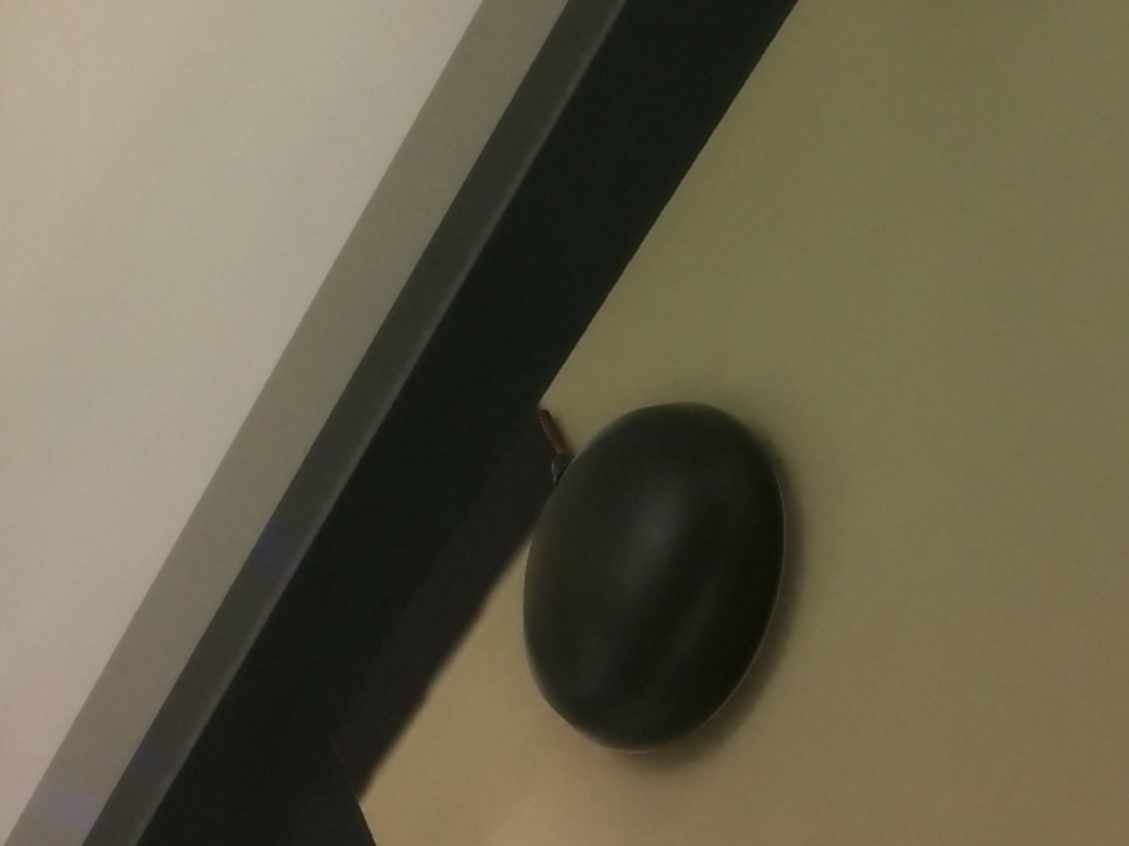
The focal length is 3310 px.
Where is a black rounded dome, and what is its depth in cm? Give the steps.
Pixel: (706, 514)
Edges: (639, 753), (668, 403)
Apparent size = √((668 − 639)² + (753 − 403)²) = 351 px
True size ≈ 8.4 cm
Depth = focal length × true size / apparent size = 3310 × 8.4 / 351 = 79.2 cm
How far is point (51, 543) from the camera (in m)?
0.96
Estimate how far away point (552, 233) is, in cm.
225.2
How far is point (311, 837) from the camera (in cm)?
228.1
